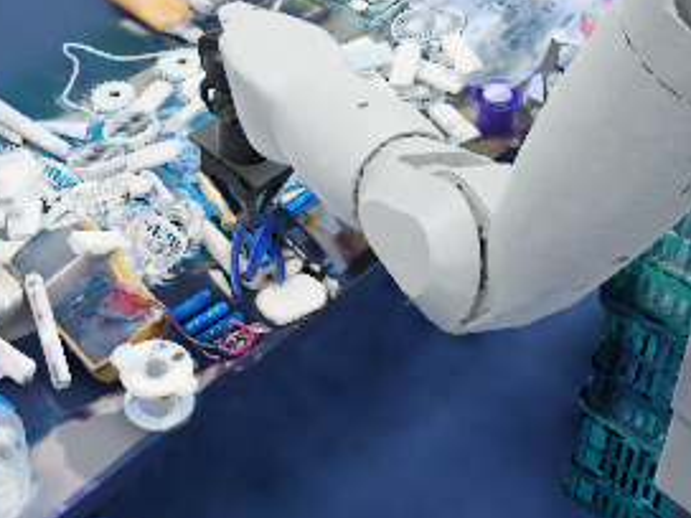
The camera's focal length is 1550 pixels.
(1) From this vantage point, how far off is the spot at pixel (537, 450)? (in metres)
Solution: About 2.43 m
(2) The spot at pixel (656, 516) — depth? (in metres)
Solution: About 2.24 m
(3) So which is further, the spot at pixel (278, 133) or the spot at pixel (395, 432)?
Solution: The spot at pixel (395, 432)
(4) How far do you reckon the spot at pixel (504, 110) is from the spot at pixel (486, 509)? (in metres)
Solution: About 0.81 m
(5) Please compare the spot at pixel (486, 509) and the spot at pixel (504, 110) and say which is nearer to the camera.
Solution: The spot at pixel (504, 110)
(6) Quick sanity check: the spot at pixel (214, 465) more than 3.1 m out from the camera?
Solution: Nope
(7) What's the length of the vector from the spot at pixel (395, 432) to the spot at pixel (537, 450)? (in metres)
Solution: About 0.23 m
